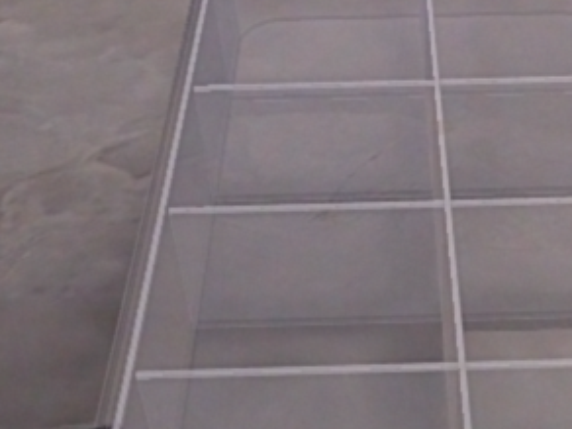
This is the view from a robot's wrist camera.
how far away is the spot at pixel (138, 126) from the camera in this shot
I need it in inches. 7
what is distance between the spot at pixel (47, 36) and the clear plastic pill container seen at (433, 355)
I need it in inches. 5
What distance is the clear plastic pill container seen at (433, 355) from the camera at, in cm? 10
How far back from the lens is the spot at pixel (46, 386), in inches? 5
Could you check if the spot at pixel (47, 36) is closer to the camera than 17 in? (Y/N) Y.
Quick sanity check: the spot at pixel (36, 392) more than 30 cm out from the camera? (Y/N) N.
